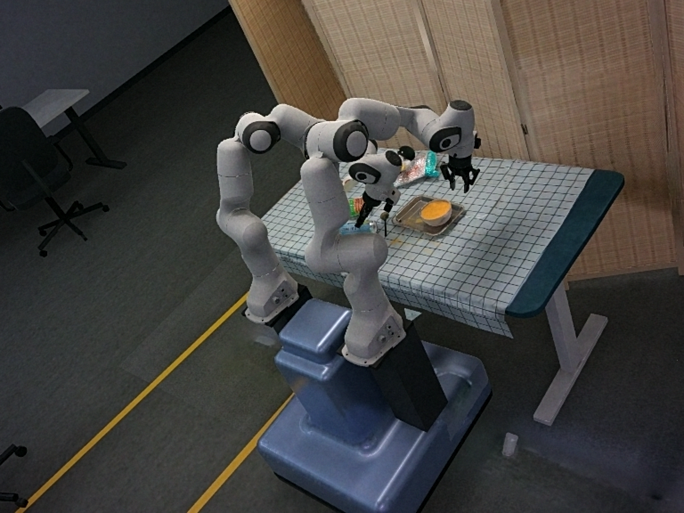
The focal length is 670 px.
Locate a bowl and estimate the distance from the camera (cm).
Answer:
(431, 215), 244.4 cm

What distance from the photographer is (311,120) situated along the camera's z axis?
218.1 centimetres

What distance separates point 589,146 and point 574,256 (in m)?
0.625

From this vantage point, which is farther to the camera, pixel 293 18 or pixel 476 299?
pixel 293 18

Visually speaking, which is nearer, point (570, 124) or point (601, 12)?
point (601, 12)

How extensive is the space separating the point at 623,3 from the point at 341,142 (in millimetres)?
1136

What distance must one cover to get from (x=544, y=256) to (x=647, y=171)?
0.737 m

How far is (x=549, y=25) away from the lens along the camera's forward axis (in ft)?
7.411

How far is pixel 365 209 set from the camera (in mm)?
2435

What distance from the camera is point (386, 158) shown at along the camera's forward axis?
2271 mm

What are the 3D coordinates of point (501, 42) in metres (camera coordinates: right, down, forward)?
(0.552, -0.739, 2.312)

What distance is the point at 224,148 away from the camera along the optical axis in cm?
214.1

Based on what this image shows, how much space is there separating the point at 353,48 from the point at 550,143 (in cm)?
94.9

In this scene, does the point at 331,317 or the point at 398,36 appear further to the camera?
the point at 398,36

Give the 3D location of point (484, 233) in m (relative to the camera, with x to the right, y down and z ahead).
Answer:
(0.496, -0.079, 2.326)

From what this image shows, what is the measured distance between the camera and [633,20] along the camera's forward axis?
220.9cm

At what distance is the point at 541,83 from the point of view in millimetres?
2391

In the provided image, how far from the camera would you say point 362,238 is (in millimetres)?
1893
